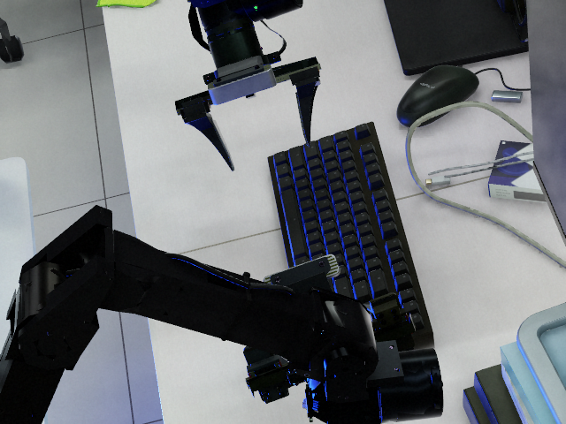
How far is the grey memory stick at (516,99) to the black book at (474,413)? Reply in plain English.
Between the grey memory stick at (516,99) and the black book at (474,413), the distance is 0.51 meters.
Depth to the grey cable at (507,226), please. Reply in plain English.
Measured from the camera, the grey cable at (507,226) is 1.77 meters away.
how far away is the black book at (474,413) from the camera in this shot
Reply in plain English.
The black book at (474,413) lies at roughly 1.56 meters from the camera.
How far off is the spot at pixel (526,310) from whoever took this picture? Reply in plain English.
The image puts the spot at pixel (526,310) at a depth of 1.68 meters.
